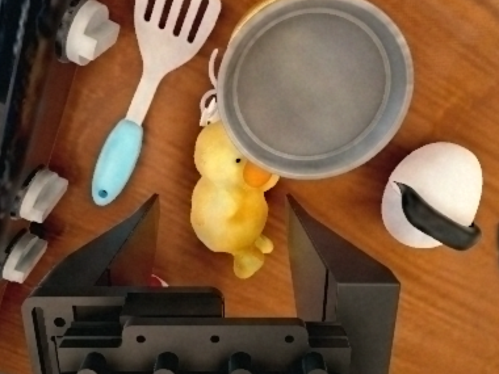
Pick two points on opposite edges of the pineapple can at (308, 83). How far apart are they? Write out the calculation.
Physical size ~ 6.5 cm
Edge pixels: (216, 83), (413, 83)
Size in the image = 413 - 216 = 197 px
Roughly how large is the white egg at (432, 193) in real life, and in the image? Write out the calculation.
Physical size ~ 4.9 cm
Edge pixels: (432, 143), (432, 246)
Size in the image = 246 - 143 = 103 px
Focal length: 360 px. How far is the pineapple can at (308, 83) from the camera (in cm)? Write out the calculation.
Depth = focal length * physical size / size in the image = 360 * 6.5 / 197 = 11.9 cm
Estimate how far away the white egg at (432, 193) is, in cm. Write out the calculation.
Depth = focal length * physical size / size in the image = 360 * 4.9 / 103 = 17.1 cm
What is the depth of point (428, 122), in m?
0.181
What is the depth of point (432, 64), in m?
0.168
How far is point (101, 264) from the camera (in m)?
0.123
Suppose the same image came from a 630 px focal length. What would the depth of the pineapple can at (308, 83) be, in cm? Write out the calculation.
Depth = focal length * physical size / size in the image = 630 * 6.5 / 197 = 20.8 cm
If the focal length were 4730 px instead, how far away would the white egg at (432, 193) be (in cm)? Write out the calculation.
Depth = focal length * physical size / size in the image = 4730 * 4.9 / 103 = 225.0 cm
